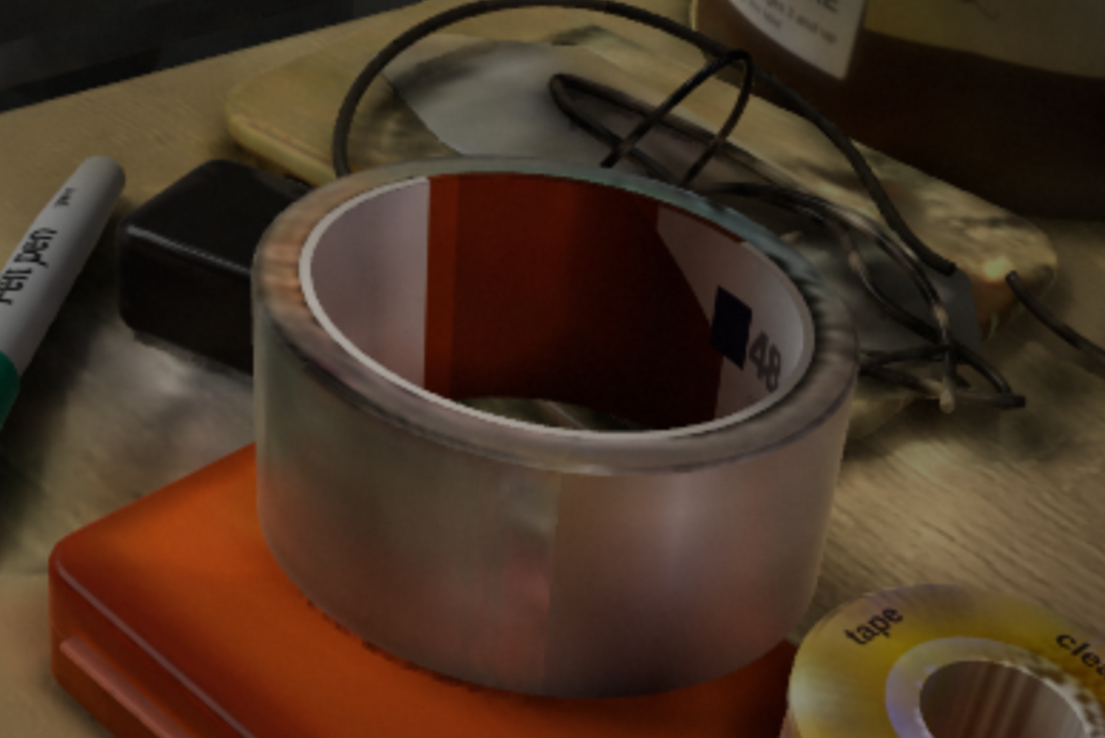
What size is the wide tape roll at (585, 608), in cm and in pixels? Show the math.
Physical size ≈ 9.9 cm
Opposite edges: (253, 371), (836, 482)
Size in the image = √((836 - 253)² + (482 - 371)²) = 593 px
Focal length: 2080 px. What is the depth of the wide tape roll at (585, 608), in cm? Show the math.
Distance = focal length × physical size / size in the image = 2080 × 9.9 / 593 = 34.7 cm
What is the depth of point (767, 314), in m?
0.377
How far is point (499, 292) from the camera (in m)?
0.398
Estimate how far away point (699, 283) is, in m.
0.388
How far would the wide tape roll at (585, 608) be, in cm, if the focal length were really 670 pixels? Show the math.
Distance = focal length × physical size / size in the image = 670 × 9.9 / 593 = 11.2 cm
